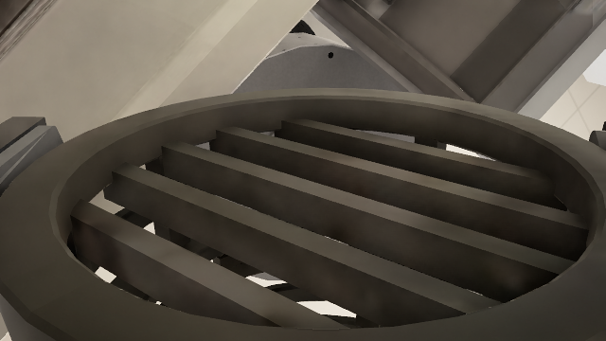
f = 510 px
Operator: If I'm looking through this camera, how far away is point x=0, y=128? Give it in cm. Number only.
Robot: 6.6
Operator: If I'm looking through this camera, how far away is point x=467, y=15? Give it in cm. Number only.
Robot: 89.7
Operator: If I'm looking through this camera, how far away is point x=581, y=252? Give it in cm. Number only.
Robot: 5.4
Operator: If I'm looking through this camera, how far away is point x=466, y=156? Give it in cm. Number only.
Robot: 7.1
